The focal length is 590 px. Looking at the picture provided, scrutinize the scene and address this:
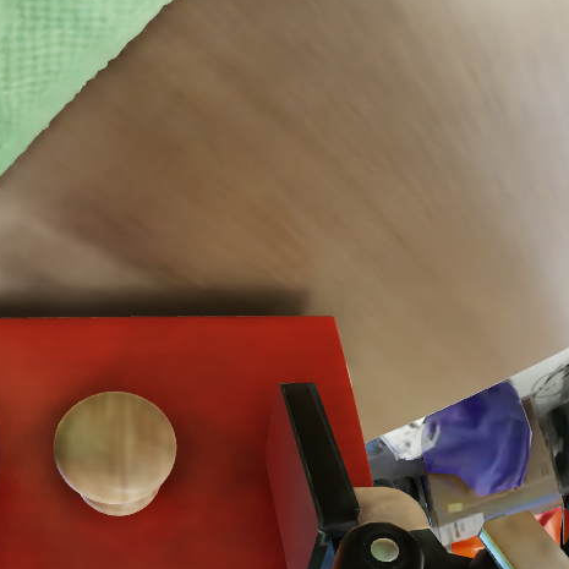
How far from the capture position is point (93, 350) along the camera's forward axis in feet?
0.446

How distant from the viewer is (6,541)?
3.94 inches

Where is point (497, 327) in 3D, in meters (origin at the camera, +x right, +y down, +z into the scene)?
(0.074, 0.013, 0.195)

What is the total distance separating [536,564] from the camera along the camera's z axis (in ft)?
0.223

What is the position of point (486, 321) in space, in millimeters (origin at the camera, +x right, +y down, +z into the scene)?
(68, 11, 191)

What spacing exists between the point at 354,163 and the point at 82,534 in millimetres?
100

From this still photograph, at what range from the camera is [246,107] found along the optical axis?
0.385 ft

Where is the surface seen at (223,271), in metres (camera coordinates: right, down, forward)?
(-0.016, -0.004, 0.154)

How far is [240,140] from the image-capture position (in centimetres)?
12.3

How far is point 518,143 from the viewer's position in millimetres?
135

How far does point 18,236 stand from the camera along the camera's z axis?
132mm

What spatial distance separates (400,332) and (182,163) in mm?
96

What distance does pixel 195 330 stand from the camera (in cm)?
14.6

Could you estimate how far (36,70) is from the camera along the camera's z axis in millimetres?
99
